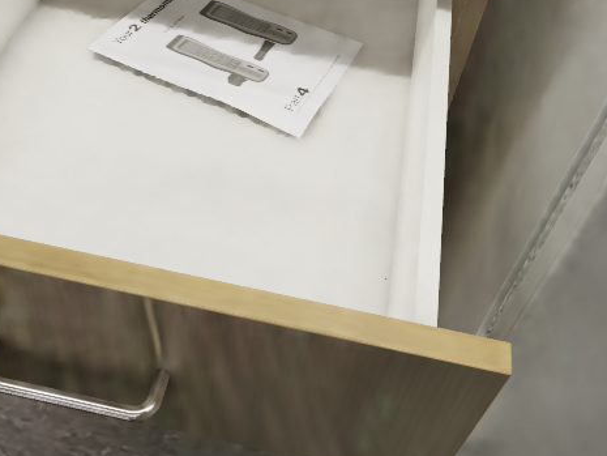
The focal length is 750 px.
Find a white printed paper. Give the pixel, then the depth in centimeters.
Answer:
(163, 45), 67.5 centimeters

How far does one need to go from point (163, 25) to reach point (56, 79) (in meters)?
0.118

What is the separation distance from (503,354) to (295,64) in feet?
1.289

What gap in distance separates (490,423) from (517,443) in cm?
4.7

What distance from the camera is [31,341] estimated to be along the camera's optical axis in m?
0.427

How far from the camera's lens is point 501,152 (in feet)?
2.614

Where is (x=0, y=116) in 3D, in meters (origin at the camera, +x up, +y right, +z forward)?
(0.091, -0.250, 0.604)

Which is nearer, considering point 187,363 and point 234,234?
point 187,363

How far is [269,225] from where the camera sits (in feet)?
1.864

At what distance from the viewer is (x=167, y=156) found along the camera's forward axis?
0.600 meters

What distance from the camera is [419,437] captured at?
43.5 centimetres

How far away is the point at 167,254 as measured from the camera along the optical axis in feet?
1.770

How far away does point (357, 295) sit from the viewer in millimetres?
538

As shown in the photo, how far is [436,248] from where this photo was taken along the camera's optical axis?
452mm

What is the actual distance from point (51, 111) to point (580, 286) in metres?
0.449

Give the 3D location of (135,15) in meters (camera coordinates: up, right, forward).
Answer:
(0.203, -0.161, 0.701)

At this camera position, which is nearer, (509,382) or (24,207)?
(24,207)

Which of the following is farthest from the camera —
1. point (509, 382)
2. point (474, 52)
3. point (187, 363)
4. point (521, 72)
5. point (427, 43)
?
point (474, 52)
